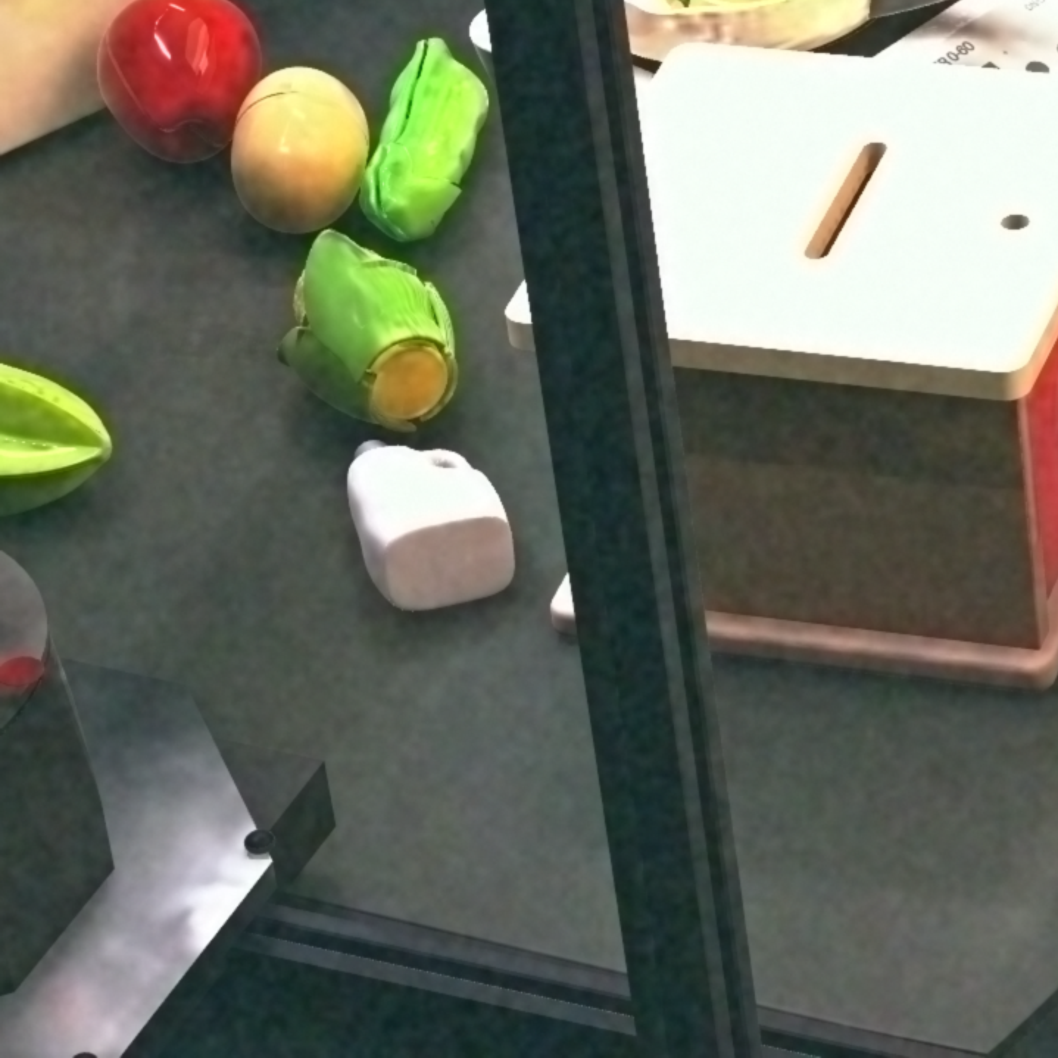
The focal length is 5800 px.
Wider than 0.03 ft? I mean the pea pod at (414, 203). Answer yes or no.
yes

